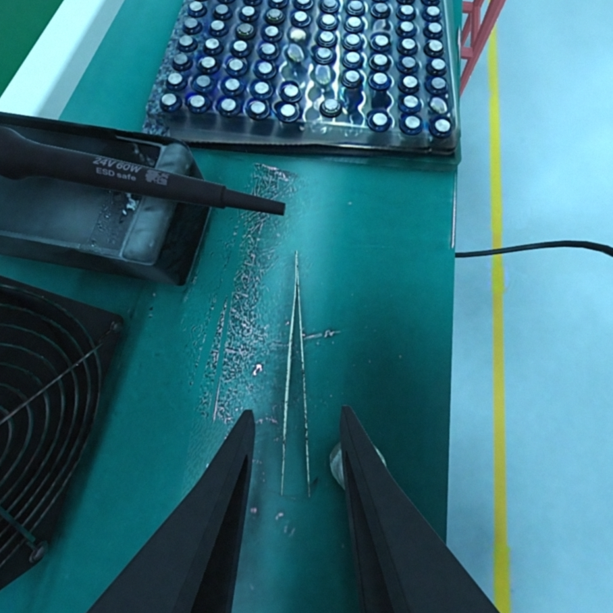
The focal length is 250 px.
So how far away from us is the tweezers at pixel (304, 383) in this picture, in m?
0.133

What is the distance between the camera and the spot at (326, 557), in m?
0.120

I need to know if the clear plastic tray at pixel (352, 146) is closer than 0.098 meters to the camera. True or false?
false

